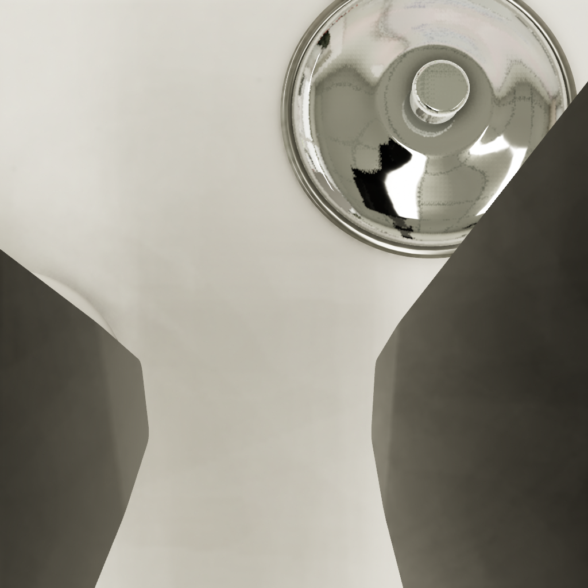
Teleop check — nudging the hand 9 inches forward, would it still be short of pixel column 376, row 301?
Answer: Nope
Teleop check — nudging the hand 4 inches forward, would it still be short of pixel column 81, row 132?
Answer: Yep
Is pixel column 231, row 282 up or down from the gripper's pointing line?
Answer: Down
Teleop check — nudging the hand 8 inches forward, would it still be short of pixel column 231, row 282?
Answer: Nope
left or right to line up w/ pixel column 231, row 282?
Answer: Left
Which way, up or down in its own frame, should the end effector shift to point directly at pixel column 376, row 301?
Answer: Down
